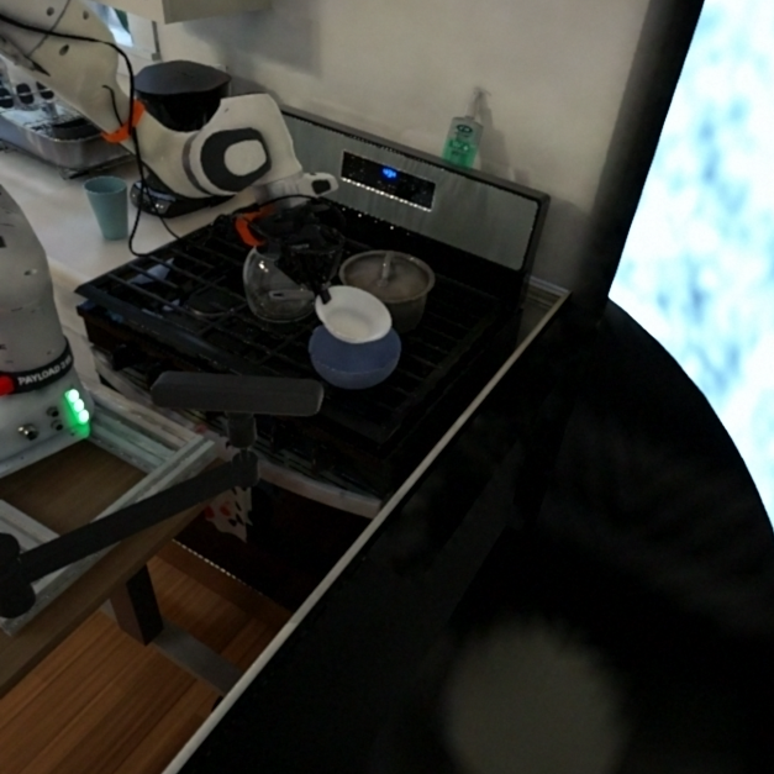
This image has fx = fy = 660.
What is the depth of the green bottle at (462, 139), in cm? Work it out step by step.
Real size ≈ 11.2 cm
Edges: (455, 165), (470, 116)
Apparent size = √((470 - 455)² + (165 - 116)²) = 51 px
Depth = focal length · real size / apparent size = 660 · 11.2 / 51 = 144.9 cm
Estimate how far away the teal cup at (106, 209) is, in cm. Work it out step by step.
Real size ≈ 14.4 cm
Edges: (104, 176), (108, 239)
Apparent size = √((108 - 104)² + (239 - 176)²) = 63 px
Depth = focal length · real size / apparent size = 660 · 14.4 / 63 = 150.9 cm
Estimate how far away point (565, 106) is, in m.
1.40
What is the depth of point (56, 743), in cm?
151.4
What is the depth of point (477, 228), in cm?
148.6
